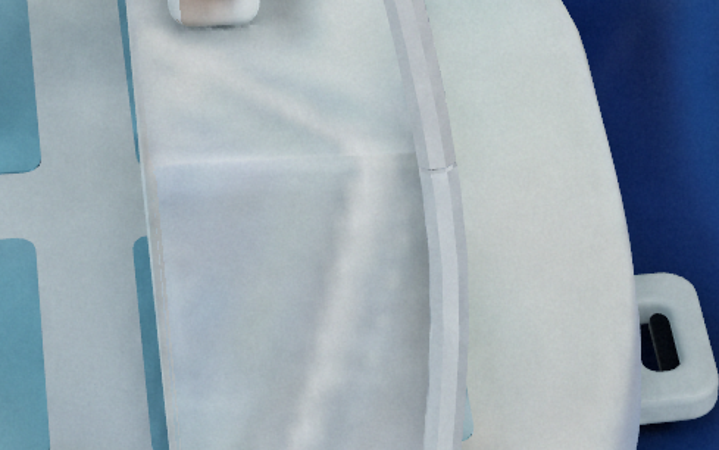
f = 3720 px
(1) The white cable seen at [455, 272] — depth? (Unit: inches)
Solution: 12.8
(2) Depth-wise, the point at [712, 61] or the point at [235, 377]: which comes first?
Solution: point at [235, 377]
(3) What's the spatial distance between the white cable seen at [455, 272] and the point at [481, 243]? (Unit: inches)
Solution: 2.7
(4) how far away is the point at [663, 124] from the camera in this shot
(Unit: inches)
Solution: 18.0
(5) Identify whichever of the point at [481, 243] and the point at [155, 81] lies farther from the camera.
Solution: point at [481, 243]
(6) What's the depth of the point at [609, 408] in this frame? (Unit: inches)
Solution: 14.8
